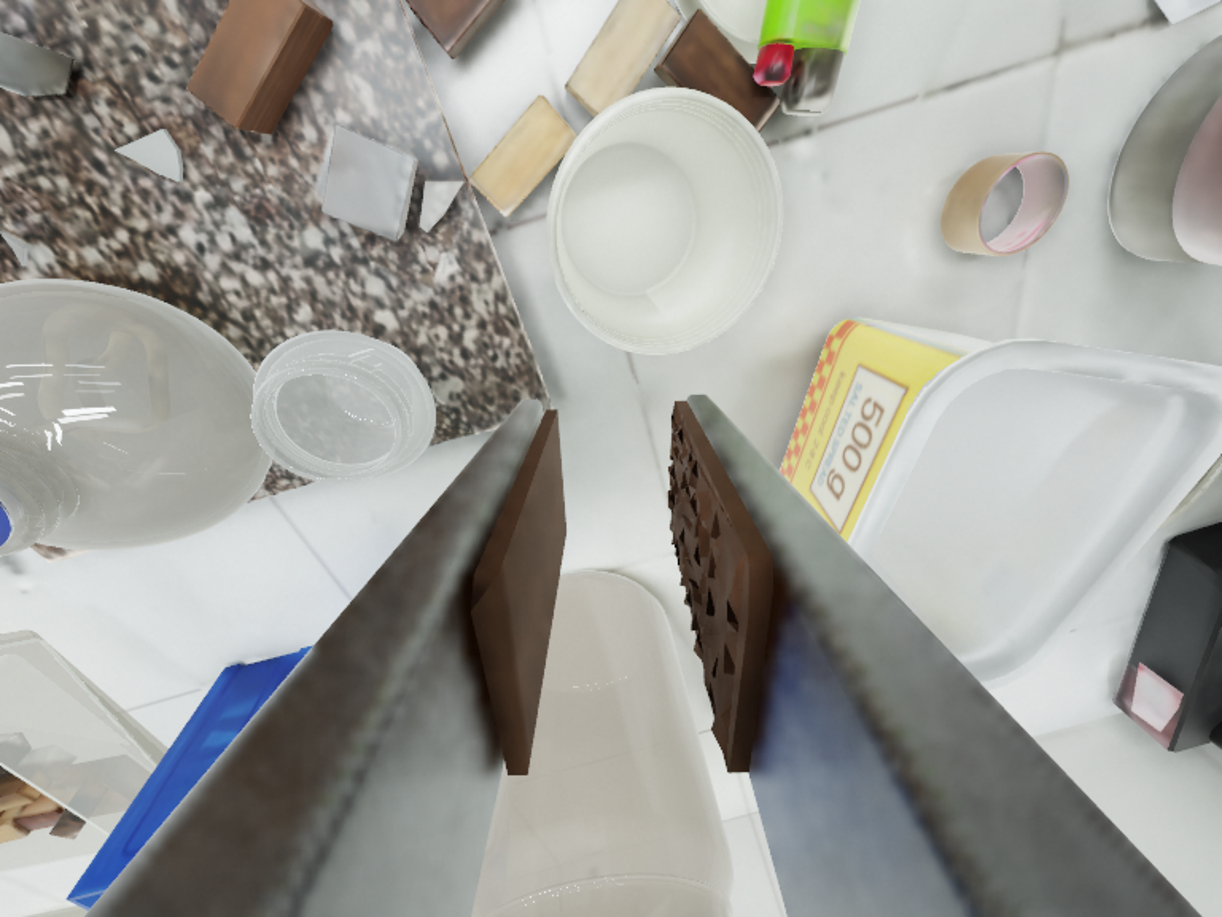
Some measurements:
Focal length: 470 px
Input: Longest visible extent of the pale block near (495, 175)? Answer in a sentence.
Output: The estimated length of the pale block near (495, 175) is 30 millimetres.
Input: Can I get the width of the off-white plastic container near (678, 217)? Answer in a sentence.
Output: The off-white plastic container near (678, 217) measures 55 millimetres across.
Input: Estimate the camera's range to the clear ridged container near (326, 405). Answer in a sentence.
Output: From where the picture was taken, the clear ridged container near (326, 405) is about 160 millimetres away.
